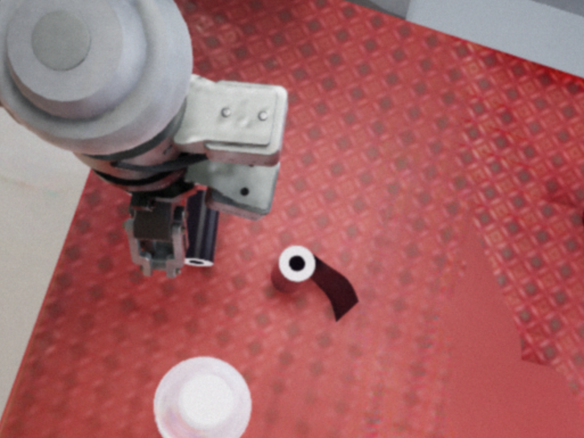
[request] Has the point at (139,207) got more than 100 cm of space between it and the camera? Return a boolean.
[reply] false
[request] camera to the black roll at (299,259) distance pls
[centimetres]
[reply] 76.3 cm
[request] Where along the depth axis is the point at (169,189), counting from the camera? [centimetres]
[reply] 60.4 cm
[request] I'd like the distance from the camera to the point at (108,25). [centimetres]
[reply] 41.7 cm
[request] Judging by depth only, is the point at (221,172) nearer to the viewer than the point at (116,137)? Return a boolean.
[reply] false
